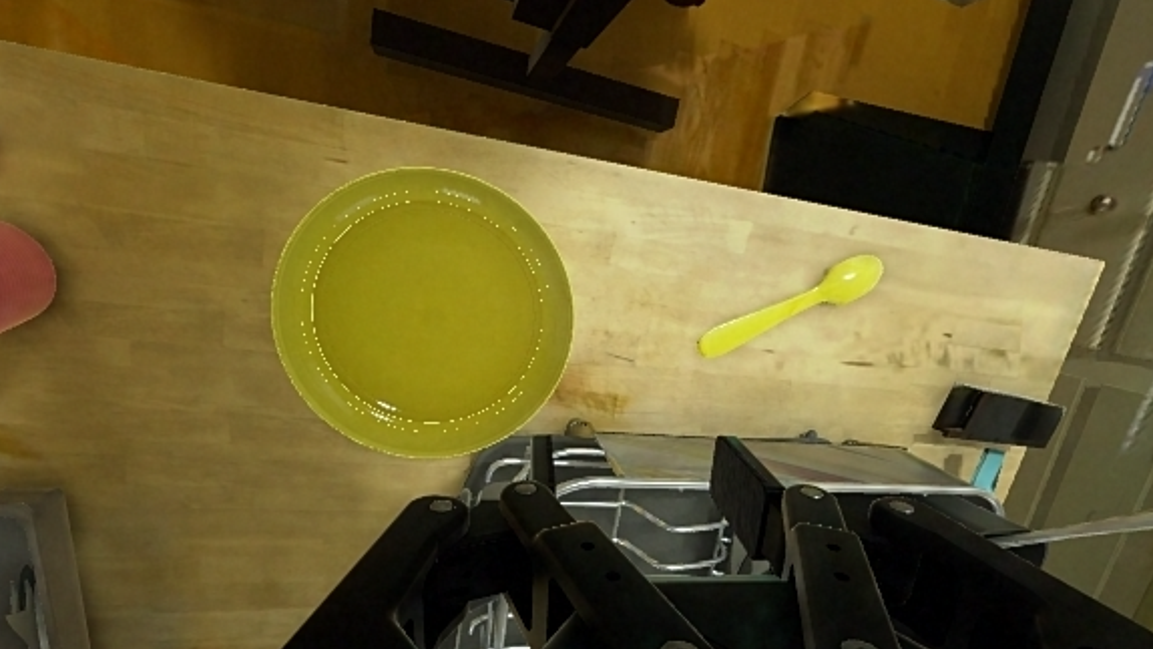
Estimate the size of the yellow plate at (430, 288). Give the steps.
Physical size ≈ 18.7 cm
Edges: (271, 312), (574, 312)
Size in pixels = 574 − 271 = 303 px
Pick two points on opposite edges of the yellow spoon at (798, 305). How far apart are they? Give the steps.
Physical size ≈ 15.8 cm
Edges: (701, 354), (881, 264)
Size in pixels = √((881 − 701)² + (354 − 264)²) = 201 px
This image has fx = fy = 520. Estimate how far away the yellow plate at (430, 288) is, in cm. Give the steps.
Distance = focal length × physical size ÷ size in pixels = 520 × 18.7 ÷ 303 = 32.1 cm
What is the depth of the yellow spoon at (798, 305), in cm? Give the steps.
Distance = focal length × physical size ÷ size in pixels = 520 × 15.8 ÷ 201 = 40.9 cm
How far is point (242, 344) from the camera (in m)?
0.330
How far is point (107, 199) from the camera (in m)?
0.291
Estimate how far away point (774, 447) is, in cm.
36.9
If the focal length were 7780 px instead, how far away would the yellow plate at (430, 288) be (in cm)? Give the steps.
Distance = focal length × physical size ÷ size in pixels = 7780 × 18.7 ÷ 303 = 480.2 cm
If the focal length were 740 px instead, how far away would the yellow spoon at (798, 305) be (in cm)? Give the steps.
Distance = focal length × physical size ÷ size in pixels = 740 × 15.8 ÷ 201 = 58.2 cm
